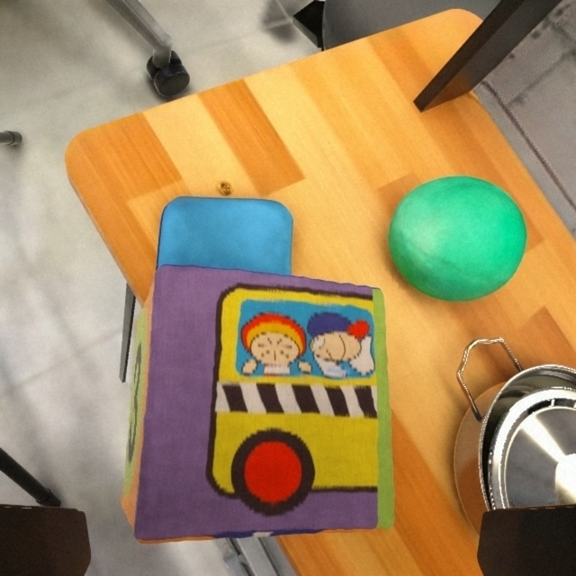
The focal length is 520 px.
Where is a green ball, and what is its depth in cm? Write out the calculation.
Pixel: (429, 229)
Opposite edges: (388, 238), (527, 238)
Size in pixels = 527 - 388 = 139 px
Real size ~ 6.2 cm
Distance = focal length * real size / size in pixels = 520 * 6.2 / 139 = 23.2 cm
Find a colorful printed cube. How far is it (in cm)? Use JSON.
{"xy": [284, 383], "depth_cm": 15.4}
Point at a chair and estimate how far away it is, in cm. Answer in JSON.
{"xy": [164, 78], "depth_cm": 87.6}
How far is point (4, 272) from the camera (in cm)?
75.7
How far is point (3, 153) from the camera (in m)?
0.808
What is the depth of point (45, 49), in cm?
88.3
